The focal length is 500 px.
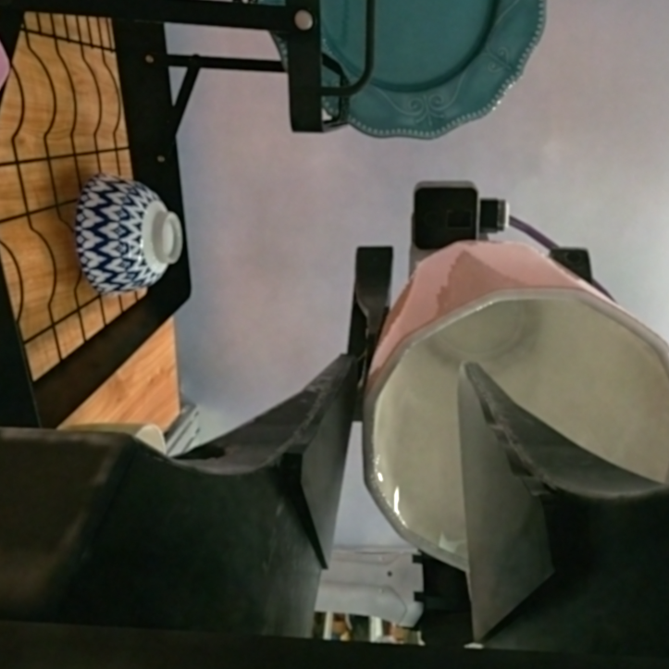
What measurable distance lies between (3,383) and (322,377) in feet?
0.935

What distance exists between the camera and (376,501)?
132 mm

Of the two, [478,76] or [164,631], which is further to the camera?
[478,76]

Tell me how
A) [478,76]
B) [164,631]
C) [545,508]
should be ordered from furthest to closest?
1. [478,76]
2. [545,508]
3. [164,631]

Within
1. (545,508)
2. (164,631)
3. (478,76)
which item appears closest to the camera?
(164,631)

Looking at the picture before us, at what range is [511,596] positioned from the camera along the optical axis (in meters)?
0.075

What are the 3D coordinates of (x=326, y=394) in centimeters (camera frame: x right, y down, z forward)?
(0.0, 1.3, 11.0)

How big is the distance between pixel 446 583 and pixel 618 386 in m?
0.472

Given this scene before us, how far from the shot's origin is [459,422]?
0.140 meters

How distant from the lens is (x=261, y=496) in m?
0.069

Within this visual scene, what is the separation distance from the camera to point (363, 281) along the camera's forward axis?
26.3cm

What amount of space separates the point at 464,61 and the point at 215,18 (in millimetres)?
199

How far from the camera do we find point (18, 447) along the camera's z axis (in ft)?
0.128

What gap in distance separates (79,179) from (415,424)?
0.405 meters

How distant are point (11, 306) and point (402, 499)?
271 mm

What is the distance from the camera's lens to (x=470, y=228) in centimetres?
29.9

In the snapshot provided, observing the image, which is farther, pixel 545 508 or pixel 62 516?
pixel 545 508

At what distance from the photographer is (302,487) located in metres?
0.081

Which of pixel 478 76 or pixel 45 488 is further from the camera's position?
pixel 478 76

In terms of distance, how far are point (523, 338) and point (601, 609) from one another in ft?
0.595

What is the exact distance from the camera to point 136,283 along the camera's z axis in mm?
495

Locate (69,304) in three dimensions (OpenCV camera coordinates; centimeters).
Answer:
(-23.6, -3.1, 50.4)

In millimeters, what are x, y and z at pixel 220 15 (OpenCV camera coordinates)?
(-52, -157, 244)
